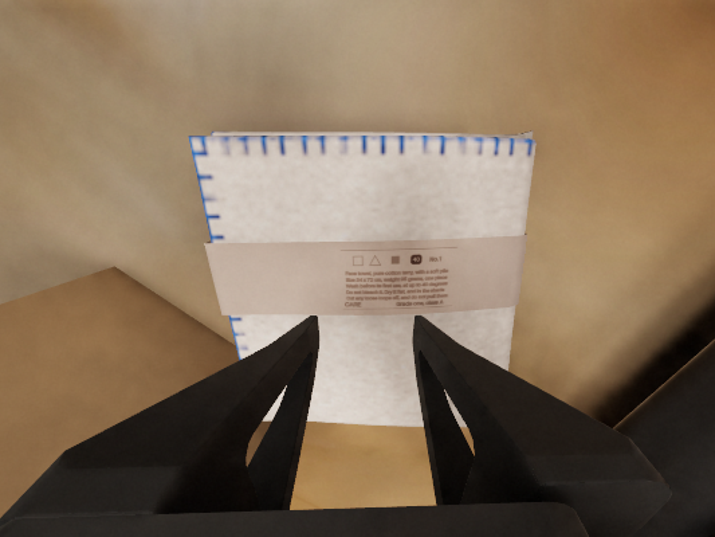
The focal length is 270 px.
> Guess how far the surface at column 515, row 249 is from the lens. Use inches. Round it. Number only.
5
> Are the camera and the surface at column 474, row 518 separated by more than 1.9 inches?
No
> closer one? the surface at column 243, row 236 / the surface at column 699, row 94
surface at column 243, row 236
